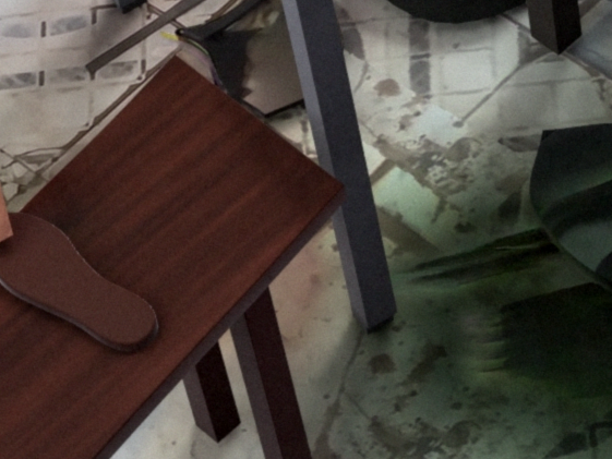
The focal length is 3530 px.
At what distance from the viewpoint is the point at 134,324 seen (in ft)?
12.482

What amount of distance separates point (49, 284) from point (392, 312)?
24.24 inches

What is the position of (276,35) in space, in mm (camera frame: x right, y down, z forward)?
(-38, -254, 4614)

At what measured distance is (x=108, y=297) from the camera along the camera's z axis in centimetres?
382.5

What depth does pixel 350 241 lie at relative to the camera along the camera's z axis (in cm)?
417.1

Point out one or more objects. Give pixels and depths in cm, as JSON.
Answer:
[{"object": "brown shoe sole", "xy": [19, 260], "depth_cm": 385.8}]

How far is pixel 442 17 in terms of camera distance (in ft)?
15.040

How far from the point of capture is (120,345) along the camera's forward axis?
3.796m

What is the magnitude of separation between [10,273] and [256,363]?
304 mm

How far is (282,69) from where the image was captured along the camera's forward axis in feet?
15.018

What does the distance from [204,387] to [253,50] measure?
598mm

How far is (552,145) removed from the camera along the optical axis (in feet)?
14.478

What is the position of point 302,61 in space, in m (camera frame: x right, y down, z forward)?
(-0.004, -0.187, 3.924)

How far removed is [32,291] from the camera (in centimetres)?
383.5
